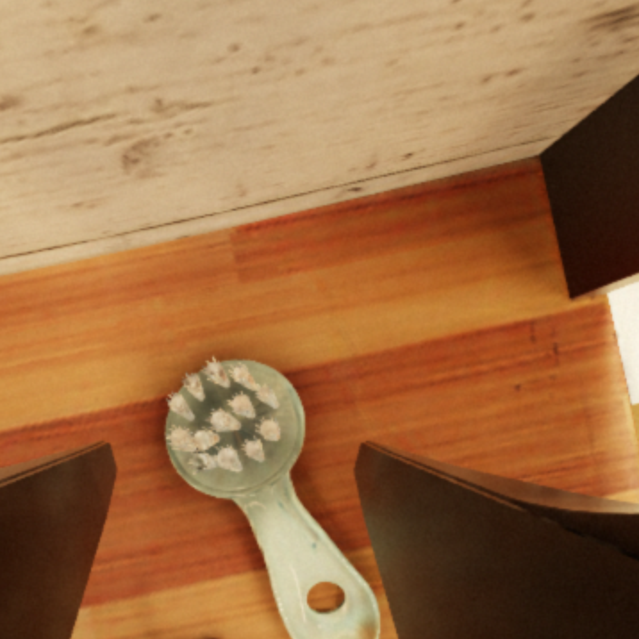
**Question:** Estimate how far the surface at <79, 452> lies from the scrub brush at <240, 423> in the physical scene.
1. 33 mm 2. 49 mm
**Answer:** 2

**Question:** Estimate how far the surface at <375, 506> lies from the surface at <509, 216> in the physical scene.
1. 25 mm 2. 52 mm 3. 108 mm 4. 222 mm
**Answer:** 3

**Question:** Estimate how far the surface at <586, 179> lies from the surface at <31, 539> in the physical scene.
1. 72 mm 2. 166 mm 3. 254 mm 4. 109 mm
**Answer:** 2

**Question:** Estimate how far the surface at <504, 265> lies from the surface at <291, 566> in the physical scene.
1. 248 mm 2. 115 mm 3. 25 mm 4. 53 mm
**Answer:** 2

